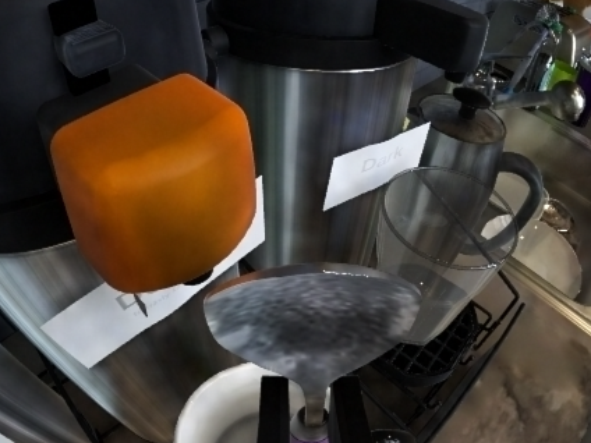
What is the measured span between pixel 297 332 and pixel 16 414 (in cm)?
22.9

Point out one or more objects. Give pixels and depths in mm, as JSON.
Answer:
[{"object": "coffee dispenser", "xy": [85, 174], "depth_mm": 64}, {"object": "black rack", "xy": [485, 362], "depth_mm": 289}, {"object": "purple handled spoon", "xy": [325, 304], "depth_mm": 67}, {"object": "clear plastic container", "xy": [443, 236], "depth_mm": 302}]

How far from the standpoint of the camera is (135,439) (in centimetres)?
33.1

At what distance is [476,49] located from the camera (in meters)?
0.170

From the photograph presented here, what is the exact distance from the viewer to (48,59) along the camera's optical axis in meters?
0.083

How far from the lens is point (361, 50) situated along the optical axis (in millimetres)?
199

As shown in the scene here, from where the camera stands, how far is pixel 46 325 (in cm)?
12.1

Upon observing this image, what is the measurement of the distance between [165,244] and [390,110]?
202mm

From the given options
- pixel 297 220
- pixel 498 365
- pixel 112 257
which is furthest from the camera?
pixel 498 365

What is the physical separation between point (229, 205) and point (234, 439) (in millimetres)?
217

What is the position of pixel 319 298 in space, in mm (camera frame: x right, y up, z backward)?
(4, -13, -65)

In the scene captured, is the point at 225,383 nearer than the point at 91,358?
No

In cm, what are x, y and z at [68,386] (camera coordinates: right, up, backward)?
(-24.3, -17.9, -36.0)

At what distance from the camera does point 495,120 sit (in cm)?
36.7

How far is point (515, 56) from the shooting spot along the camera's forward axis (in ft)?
1.833

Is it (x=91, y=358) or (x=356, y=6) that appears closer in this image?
(x=91, y=358)

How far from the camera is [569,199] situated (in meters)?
0.799

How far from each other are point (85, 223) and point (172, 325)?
0.370ft
